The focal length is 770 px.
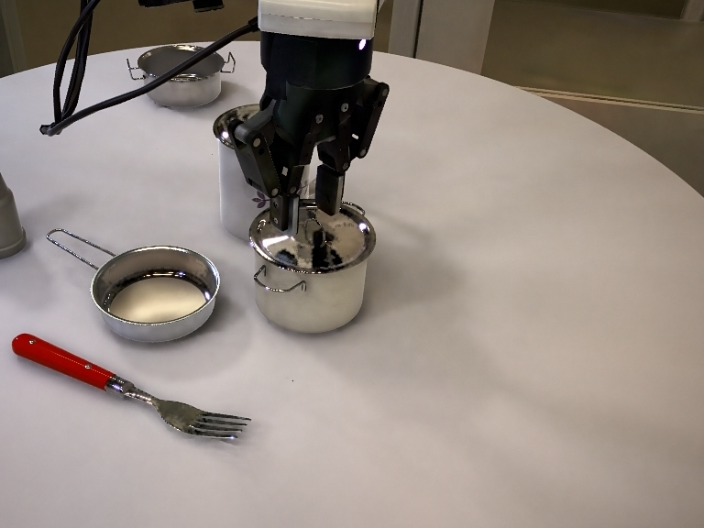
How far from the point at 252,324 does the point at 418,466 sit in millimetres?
180

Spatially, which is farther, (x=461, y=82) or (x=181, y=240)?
(x=461, y=82)

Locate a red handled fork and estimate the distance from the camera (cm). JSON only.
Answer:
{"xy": [25, 346], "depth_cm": 55.6}

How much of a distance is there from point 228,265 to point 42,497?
25.6cm

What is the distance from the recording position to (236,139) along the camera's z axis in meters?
0.506

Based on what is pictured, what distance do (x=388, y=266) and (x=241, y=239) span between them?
0.445 ft

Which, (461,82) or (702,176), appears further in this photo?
(702,176)

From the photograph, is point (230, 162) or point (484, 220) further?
point (484, 220)

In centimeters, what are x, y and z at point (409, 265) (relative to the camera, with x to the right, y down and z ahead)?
(5.2, 0.1, 69.1)

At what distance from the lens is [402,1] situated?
1848 mm

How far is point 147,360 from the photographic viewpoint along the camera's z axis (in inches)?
22.53

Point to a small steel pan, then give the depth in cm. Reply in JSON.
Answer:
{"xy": [138, 309], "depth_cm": 61.5}

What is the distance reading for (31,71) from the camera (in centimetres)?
94.0

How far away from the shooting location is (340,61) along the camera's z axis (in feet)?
1.570

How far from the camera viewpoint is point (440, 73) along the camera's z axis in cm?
103.1

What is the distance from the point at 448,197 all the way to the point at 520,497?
0.360 meters

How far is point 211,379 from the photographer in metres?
0.563

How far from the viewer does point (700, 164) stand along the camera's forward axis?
6.675 ft

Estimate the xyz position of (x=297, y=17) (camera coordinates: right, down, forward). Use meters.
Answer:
(-0.029, -0.130, 0.406)
